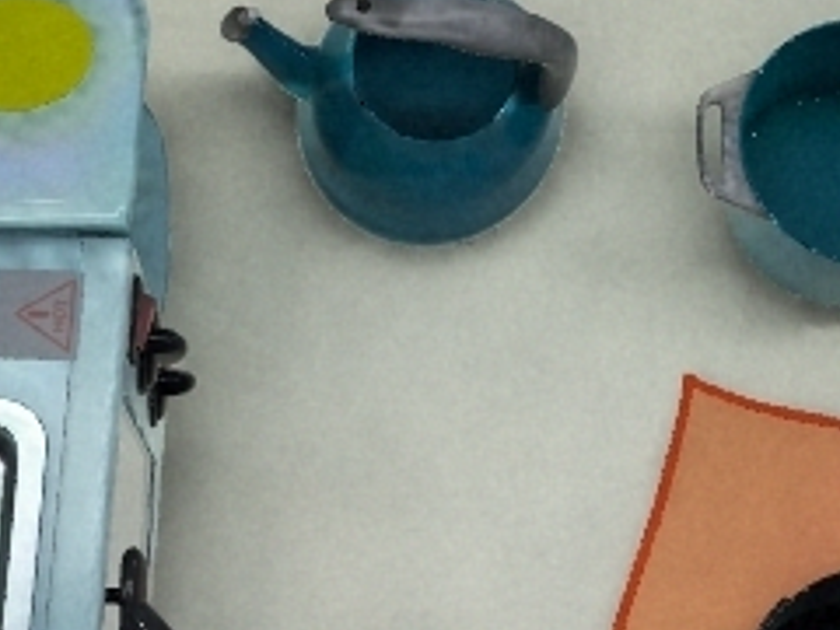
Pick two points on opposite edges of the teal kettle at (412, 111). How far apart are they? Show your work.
True size ~ 12.9 cm
Opposite edges: (297, 134), (573, 81)
Size in the image = sqrt((573 - 297)**2 + (134 - 81)**2) = 281 px
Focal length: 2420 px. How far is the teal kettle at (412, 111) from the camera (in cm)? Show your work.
Depth = focal length * true size / size in the image = 2420 * 12.9 / 281 = 111.1 cm
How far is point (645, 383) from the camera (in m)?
1.087
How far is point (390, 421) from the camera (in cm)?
107.1
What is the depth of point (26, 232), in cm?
87.5
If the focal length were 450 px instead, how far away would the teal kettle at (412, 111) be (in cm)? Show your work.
Depth = focal length * true size / size in the image = 450 * 12.9 / 281 = 20.7 cm
